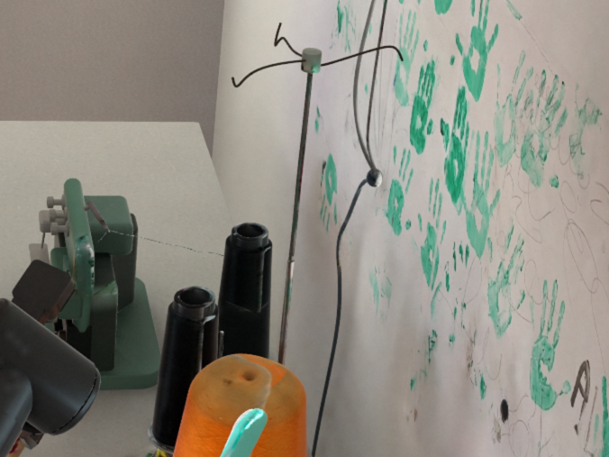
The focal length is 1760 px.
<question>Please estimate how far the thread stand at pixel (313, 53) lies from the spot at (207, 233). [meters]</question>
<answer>0.78</answer>
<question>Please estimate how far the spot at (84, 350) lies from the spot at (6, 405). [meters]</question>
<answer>0.66</answer>
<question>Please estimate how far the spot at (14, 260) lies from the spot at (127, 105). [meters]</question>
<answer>1.19</answer>
